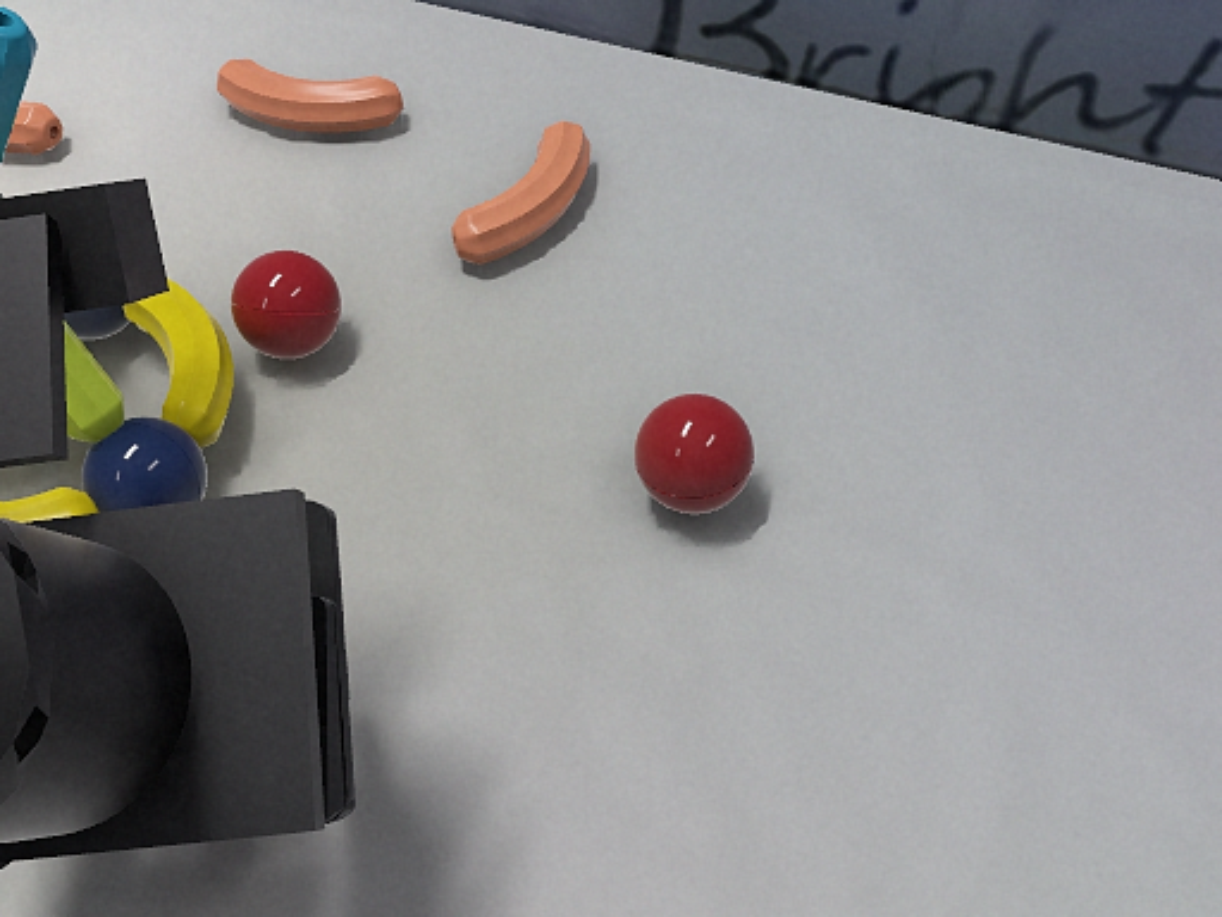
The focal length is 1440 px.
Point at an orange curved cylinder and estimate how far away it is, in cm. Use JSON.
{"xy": [340, 111], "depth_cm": 54.5}
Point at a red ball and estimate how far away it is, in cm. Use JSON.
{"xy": [705, 435], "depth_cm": 40.5}
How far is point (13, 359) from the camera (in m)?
0.276
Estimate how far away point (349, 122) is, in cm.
54.8
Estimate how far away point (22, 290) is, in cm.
27.9
